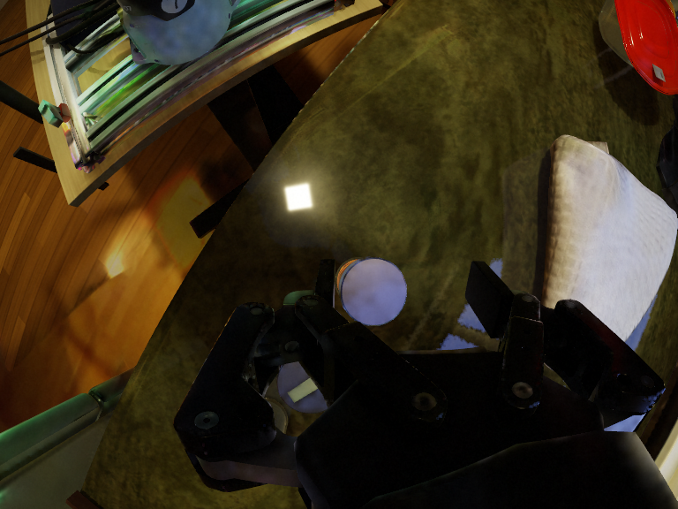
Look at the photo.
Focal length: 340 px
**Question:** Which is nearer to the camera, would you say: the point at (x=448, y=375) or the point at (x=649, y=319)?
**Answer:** point at (x=448, y=375)

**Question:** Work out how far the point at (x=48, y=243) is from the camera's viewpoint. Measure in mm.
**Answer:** 1163

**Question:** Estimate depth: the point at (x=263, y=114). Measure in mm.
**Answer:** 1054

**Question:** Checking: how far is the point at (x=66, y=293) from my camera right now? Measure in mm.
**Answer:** 1158

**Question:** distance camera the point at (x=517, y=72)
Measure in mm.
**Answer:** 321

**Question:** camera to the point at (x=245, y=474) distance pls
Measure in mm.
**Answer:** 68

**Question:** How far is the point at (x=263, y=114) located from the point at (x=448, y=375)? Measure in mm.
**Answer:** 1128

